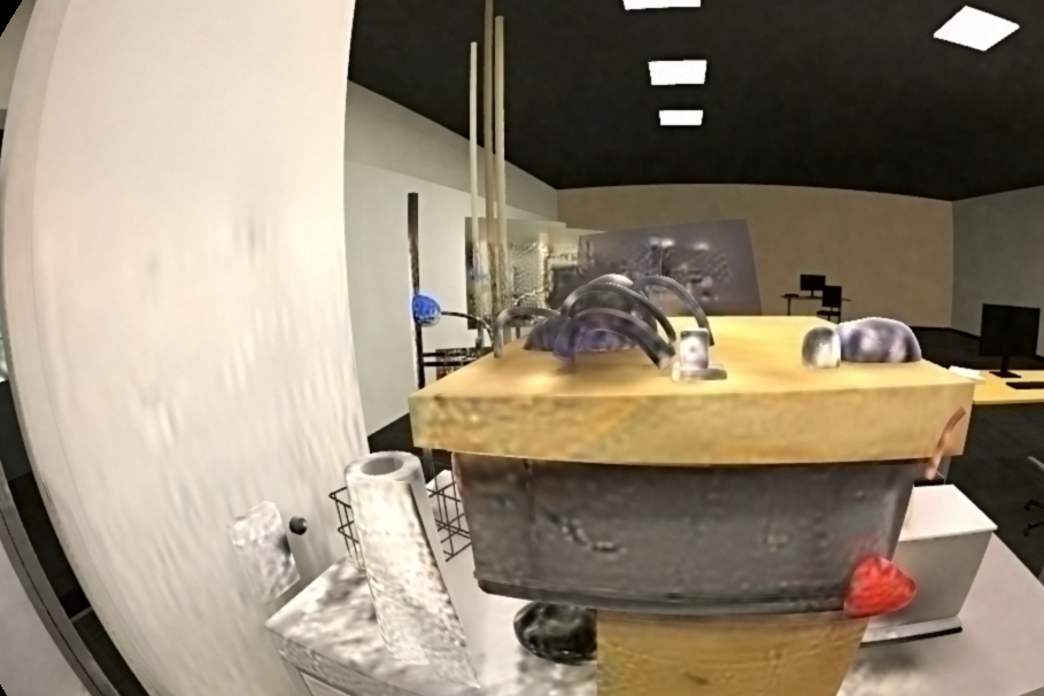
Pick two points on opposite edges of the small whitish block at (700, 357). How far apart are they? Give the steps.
Real size ~ 2.7 cm
Edges: (700, 328), (700, 380)
Size in pixels = 380 - 328 = 52 px
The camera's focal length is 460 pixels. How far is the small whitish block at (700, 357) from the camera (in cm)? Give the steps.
Depth = focal length * real size / size in pixels = 460 * 2.7 / 52 = 23.9 cm
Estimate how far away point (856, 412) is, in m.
0.197
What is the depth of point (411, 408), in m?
0.254
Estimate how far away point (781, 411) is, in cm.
20.6
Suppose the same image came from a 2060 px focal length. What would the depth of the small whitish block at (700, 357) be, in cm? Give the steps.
Depth = focal length * real size / size in pixels = 2060 * 2.7 / 52 = 107.0 cm
